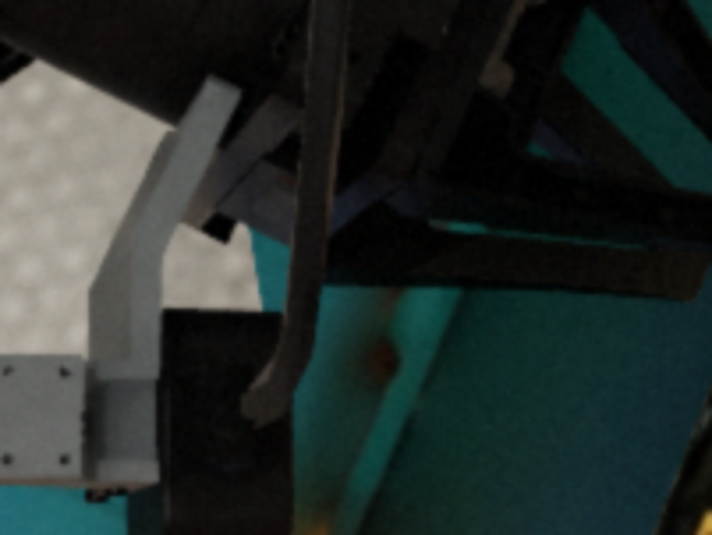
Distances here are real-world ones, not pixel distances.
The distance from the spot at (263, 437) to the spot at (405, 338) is 0.080 m.
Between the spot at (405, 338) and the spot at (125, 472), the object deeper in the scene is the spot at (405, 338).
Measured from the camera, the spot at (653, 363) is 0.389 m away.
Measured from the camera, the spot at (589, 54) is 0.419 m away.
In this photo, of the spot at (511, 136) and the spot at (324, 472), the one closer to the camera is the spot at (511, 136).
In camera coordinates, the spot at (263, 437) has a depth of 0.326 m.
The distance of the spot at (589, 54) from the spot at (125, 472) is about 0.162 m.
